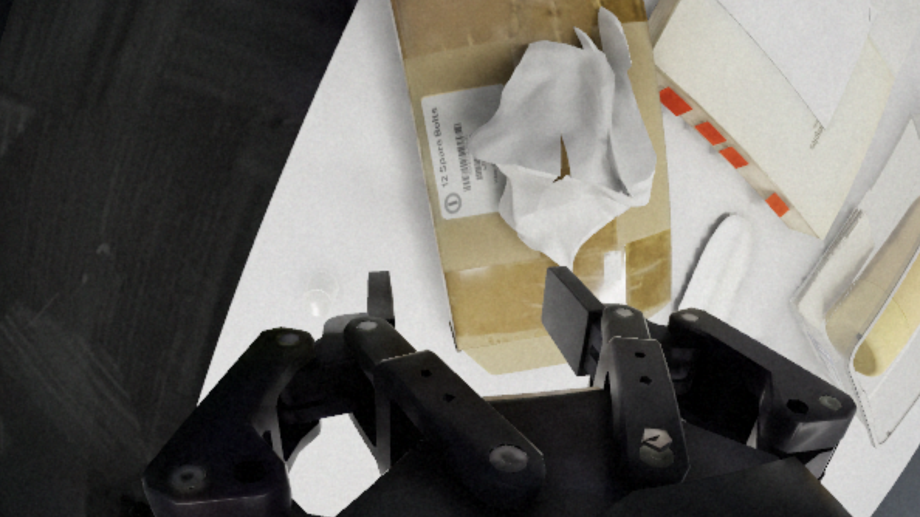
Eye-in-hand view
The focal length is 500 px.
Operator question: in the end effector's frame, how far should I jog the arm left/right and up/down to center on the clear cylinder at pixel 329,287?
2.4 inches to the left; 2.7 inches down
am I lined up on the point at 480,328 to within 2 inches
nope
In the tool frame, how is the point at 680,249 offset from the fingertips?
8.7 inches to the right; 2.2 inches down; 7.0 inches forward
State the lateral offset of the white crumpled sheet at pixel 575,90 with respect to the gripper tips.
3.0 inches to the right
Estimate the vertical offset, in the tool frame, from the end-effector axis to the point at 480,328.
3.5 inches down
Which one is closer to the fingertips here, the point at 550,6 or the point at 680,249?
the point at 550,6
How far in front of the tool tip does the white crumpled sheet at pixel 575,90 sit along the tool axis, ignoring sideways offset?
about 3.9 inches
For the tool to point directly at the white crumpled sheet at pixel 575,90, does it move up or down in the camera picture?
up
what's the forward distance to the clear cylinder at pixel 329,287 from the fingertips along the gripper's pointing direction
about 6.5 inches
